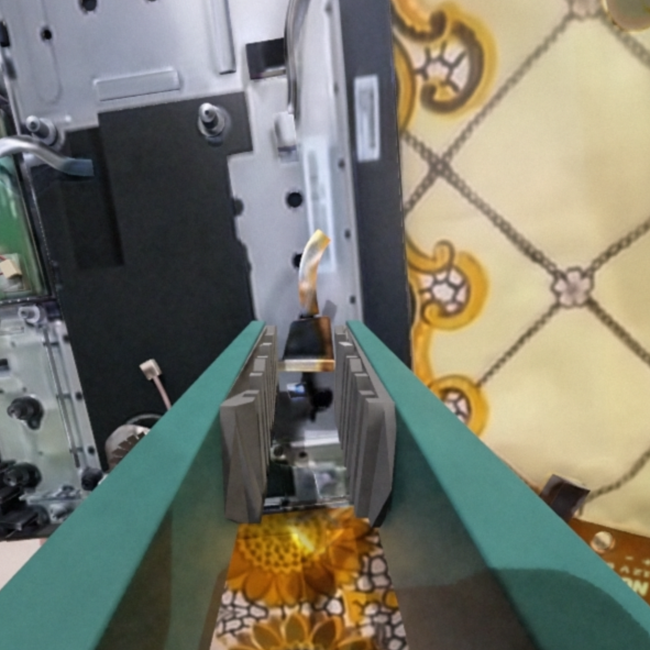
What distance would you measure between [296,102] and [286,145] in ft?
0.04

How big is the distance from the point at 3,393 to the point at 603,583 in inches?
6.28

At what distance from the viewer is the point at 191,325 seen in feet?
0.29

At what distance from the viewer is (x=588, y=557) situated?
0.058 feet

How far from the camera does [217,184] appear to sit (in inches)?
3.58

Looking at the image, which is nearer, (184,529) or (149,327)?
(184,529)

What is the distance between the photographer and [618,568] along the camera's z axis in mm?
119

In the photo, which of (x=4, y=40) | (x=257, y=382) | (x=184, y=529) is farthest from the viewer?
(x=4, y=40)

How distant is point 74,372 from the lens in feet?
0.29

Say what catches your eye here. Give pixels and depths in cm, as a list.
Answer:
- small black ribbon cable connector (307,344): 7.6 cm

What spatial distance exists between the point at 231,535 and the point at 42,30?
157 millimetres

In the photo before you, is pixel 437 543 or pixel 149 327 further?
pixel 149 327

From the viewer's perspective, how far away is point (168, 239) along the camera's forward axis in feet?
0.29

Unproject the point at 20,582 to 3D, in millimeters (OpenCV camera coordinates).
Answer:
(-19, 16, 12)

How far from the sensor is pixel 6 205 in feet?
0.28

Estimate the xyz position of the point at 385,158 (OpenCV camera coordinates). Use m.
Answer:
(0.019, -0.056, 0.102)

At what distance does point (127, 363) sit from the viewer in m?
0.09

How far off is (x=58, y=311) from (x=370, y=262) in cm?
11.8
